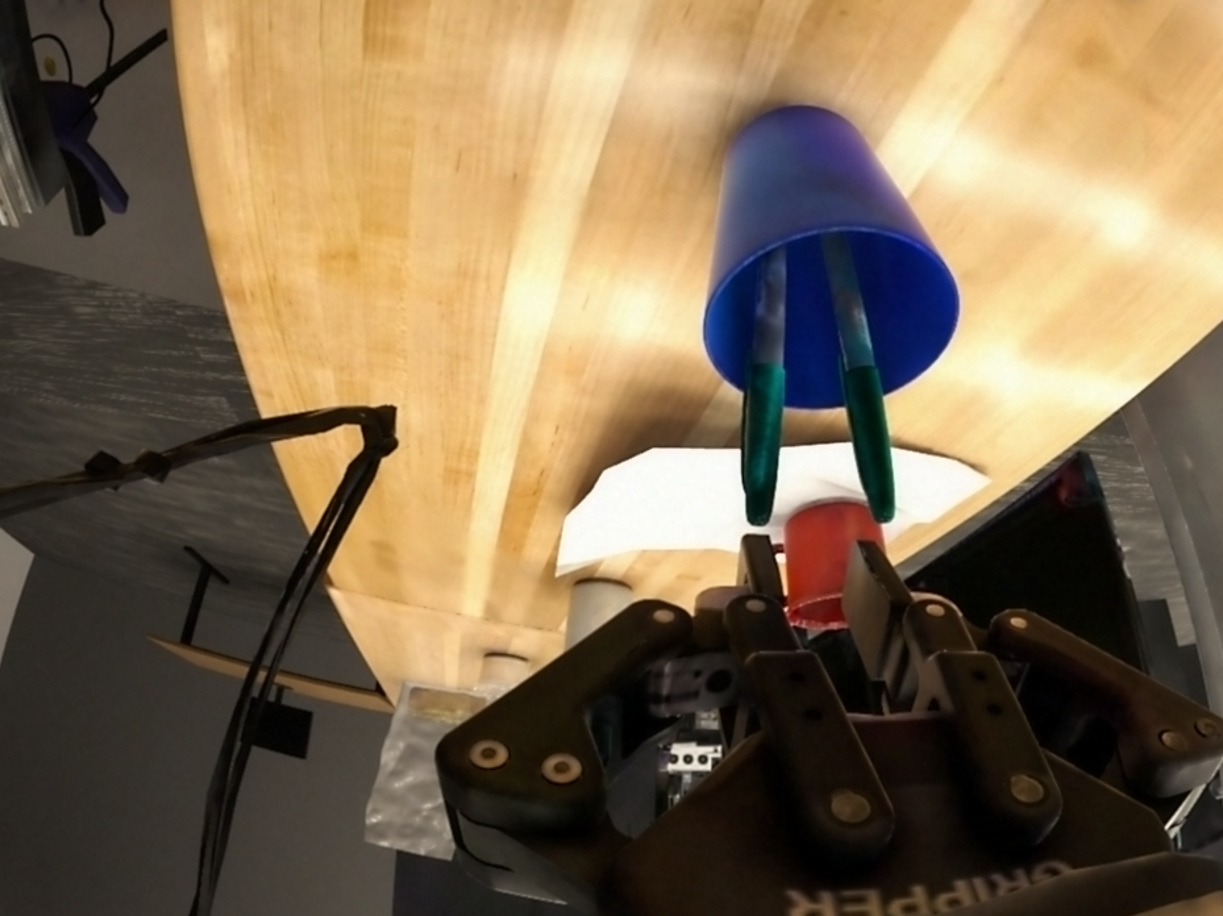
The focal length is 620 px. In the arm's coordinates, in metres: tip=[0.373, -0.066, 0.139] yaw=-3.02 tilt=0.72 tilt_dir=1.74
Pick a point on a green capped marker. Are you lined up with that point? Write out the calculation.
Green capped marker: at (852, 346)
Where the gripper would land if lowered straight down: (783, 353)
Offset right in the image ≈ 0.024 m
Offset up in the image ≈ 0.004 m
Image right, in the arm's axes = (cos(yaw), sin(yaw)) = (cos(-3.02), sin(-3.02)) = (-0.993, -0.121)
Image up, in the arm's axes = (-sin(yaw), cos(yaw)) = (0.121, -0.993)
Move = offset right × image right + offset up × image up = 0.024 × (-0.993, -0.121) + 0.004 × (0.121, -0.993) = (-0.023, -0.007) m
Goal = tip + move = (0.373, -0.066) + (-0.023, -0.007) = (0.350, -0.073) m
Length of the move = √((-0.023)² + (-0.007)²) = 0.024 m
Lined up (within 0.02 m)? 0.024 ≥ 0.02, so no
